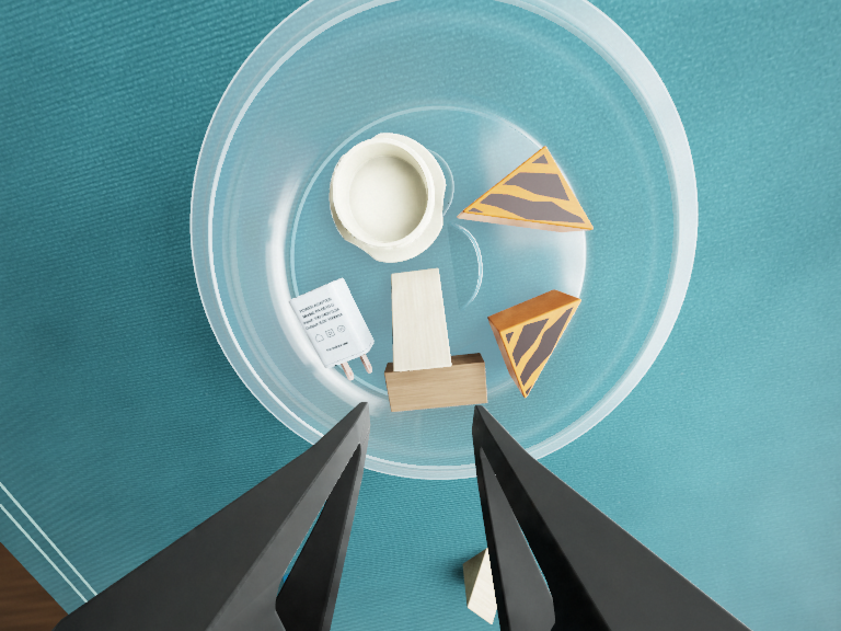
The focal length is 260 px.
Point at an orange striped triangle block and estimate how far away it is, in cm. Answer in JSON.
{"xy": [539, 204], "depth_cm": 11.2}
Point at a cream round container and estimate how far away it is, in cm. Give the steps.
Location: (391, 228)
Endpoints: (329, 198), (443, 198)
Apparent span = 443 - 329 = 114 px
Actual span ≈ 5.7 cm
Depth = focal length · actual span / apparent span = 260 · 5.7 / 114 = 13.0 cm
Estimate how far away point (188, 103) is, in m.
0.135
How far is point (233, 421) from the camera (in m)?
0.187
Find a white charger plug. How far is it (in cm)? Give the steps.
Location: (322, 319)
Endpoints: (312, 345), (363, 319)
Apparent span = √((363 - 312)² + (345 - 319)²) = 57 px
Actual span ≈ 3.1 cm
Depth = focal length · actual span / apparent span = 260 · 3.1 / 57 = 14.1 cm
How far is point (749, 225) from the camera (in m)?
0.142
